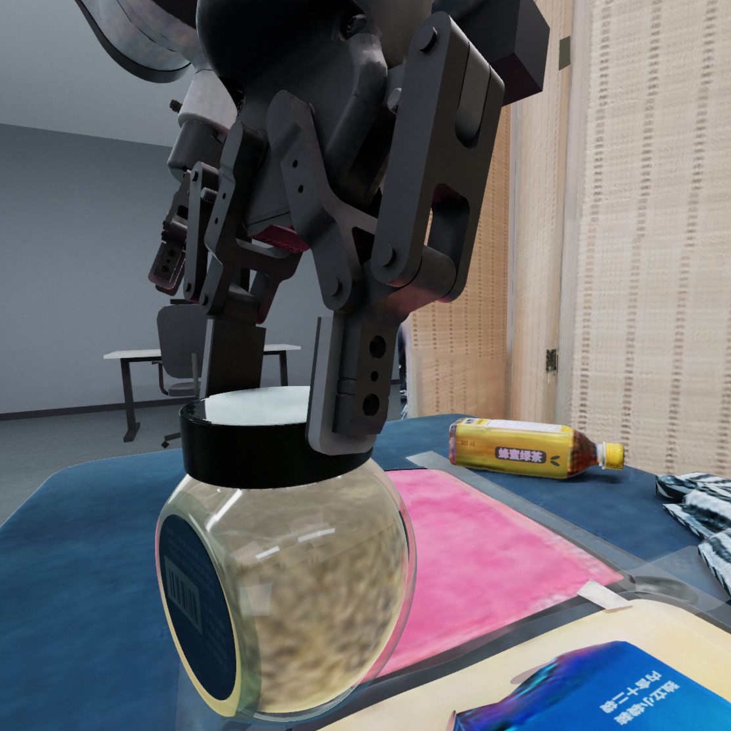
1. Is it the case that the surface at <574, 697> lies farther from the camera than the glass jar at <277, 595>? (yes/no)
yes
2. Is it the case that the surface at <481, 713> lies farther from the camera than the surface at <200, 559>? (yes/no)
yes
3. Is it the case that the surface at <517, 362> lies farther from the camera than the surface at <398, 259>? (yes/no)
yes
4. Is it the case that the surface at <427, 378> lies farther from the camera than the surface at <191, 222>? (yes/no)
yes
